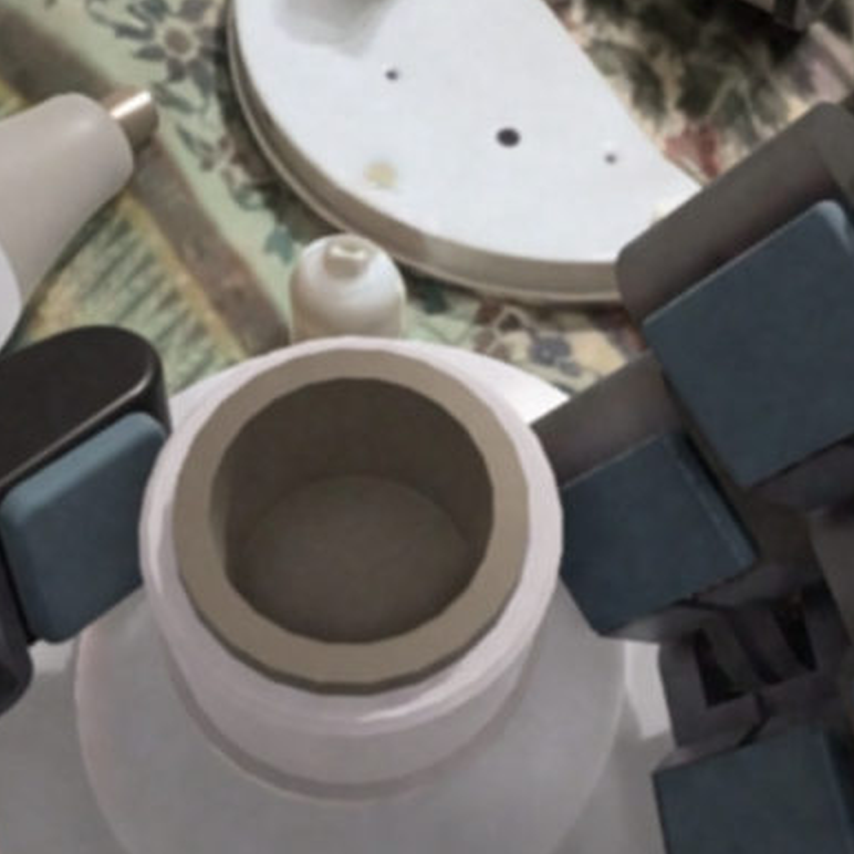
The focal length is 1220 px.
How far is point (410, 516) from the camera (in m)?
0.138
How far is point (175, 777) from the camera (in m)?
0.134
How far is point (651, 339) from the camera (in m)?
0.114
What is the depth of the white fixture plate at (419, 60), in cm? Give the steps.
Real size ~ 13.1 cm
Edge pixels: (298, 201), (550, 9)
Size in pixels = sqrt((550 - 298)**2 + (201 - 9)**2) = 317 px
Depth = focal length * real size / size in pixels = 1220 * 13.1 / 317 = 50.4 cm
